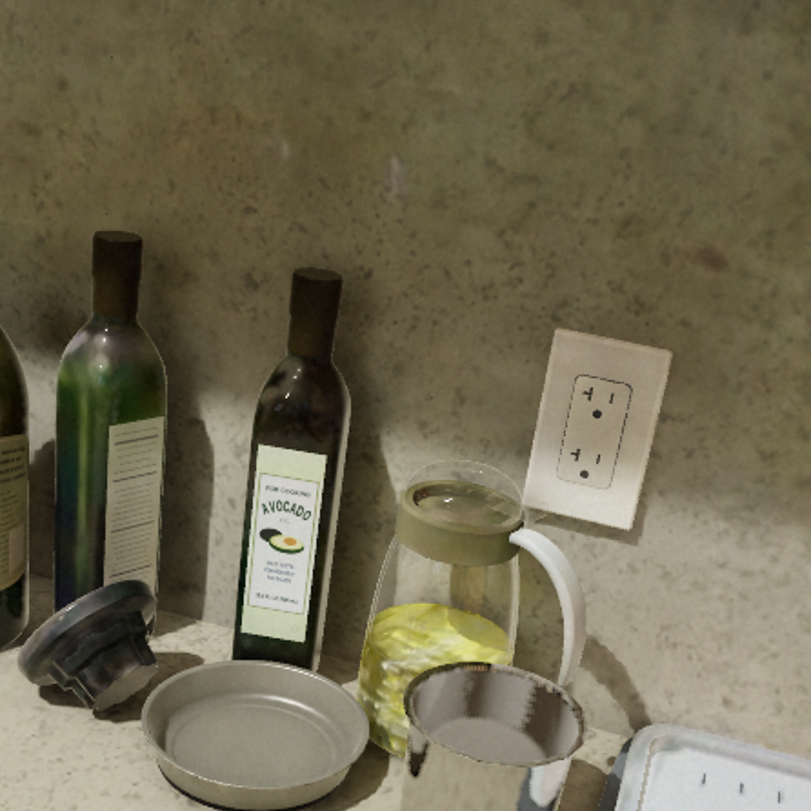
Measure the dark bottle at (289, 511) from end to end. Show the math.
Actual span ≈ 20.0 cm
Edges: (271, 661), (309, 356)
Apparent span = √((309 − 271)² + (661 − 356)²) = 307 px
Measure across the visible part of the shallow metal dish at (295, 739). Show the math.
Actual span ≈ 12.9 cm
Edges: (145, 737), (368, 737)
Apparent span = 368 − 145 = 223 px
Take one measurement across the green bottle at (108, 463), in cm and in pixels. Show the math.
Actual span ≈ 6.9 cm
Edges: (54, 462), (163, 464)
Apparent span = √((163 − 54)² + (464 − 462)²) = 109 px
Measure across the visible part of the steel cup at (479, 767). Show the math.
Actual span ≈ 8.9 cm
Edges: (403, 765), (566, 771)
Apparent span = √((566 − 403)² + (771 − 765)²) = 163 px
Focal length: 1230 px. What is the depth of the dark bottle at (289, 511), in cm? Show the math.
Distance from the camera = focal length × actual span / apparent span = 1230 × 20.0 / 307 = 80.1 cm
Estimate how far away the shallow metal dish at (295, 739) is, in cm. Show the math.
Distance from the camera = focal length × actual span / apparent span = 1230 × 12.9 / 223 = 71.2 cm
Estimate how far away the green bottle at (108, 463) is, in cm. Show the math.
Distance from the camera = focal length × actual span / apparent span = 1230 × 6.9 / 109 = 77.9 cm
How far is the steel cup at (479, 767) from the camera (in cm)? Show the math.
Distance from the camera = focal length × actual span / apparent span = 1230 × 8.9 / 163 = 67.2 cm
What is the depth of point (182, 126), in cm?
75.1
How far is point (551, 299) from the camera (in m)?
0.727
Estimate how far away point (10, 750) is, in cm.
71.6
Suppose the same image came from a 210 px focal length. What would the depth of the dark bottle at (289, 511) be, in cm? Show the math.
Distance from the camera = focal length × actual span / apparent span = 210 × 20.0 / 307 = 13.7 cm
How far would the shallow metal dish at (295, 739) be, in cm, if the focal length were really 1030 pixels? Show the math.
Distance from the camera = focal length × actual span / apparent span = 1030 × 12.9 / 223 = 59.6 cm
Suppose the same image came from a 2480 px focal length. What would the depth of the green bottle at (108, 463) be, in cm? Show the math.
Distance from the camera = focal length × actual span / apparent span = 2480 × 6.9 / 109 = 157.0 cm
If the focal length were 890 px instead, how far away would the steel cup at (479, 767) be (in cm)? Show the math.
Distance from the camera = focal length × actual span / apparent span = 890 × 8.9 / 163 = 48.6 cm
